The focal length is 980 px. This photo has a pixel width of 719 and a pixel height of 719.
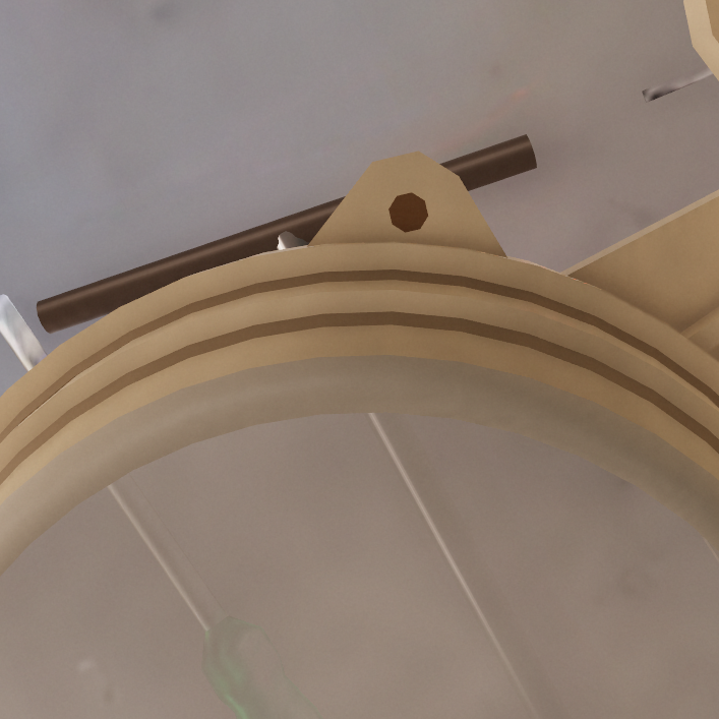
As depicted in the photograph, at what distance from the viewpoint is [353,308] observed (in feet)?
0.264

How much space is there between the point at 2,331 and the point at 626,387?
0.172 m

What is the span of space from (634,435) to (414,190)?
3.0 cm

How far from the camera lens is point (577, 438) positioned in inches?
2.80

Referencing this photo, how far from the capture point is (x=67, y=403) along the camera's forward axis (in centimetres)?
8.3

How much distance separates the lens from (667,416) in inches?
3.10

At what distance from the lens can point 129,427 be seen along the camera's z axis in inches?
2.91

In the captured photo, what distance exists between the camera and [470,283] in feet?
0.277

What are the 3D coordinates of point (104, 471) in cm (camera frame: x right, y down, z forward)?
(-1.9, 0.8, 7.3)

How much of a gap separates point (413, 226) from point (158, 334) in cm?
2.4

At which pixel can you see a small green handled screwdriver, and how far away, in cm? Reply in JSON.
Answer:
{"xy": [32, 351], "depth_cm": 21.8}

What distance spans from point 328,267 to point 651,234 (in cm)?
3.0

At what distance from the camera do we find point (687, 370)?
0.280 ft

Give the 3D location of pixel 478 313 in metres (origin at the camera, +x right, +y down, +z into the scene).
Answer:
(0.010, -0.004, 0.080)

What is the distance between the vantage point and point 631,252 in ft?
0.294
